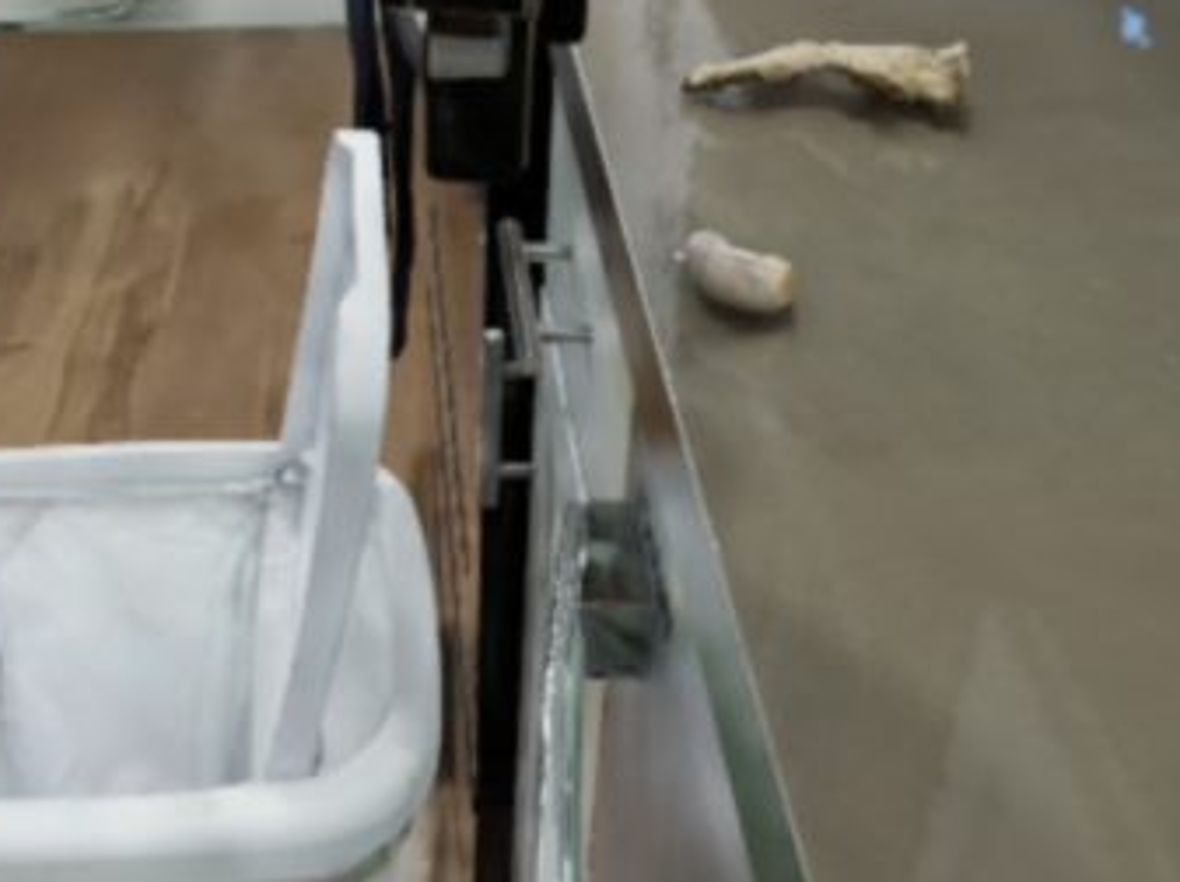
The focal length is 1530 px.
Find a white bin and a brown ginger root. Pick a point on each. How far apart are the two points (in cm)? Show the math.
White bin: at (327, 558), depth ≈ 66.9 cm
Brown ginger root: at (933, 92), depth ≈ 59.0 cm
Offset in the image plane ≈ 30.6 cm
Depth offset = 66.9 − 59.0 = 7.9 cm
Distance = √(offset in the image plane² + depth offset²) = √(30.6² + 7.9²) = 31.6 cm
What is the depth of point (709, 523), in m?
0.40
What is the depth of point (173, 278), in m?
2.28
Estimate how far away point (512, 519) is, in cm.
100.7
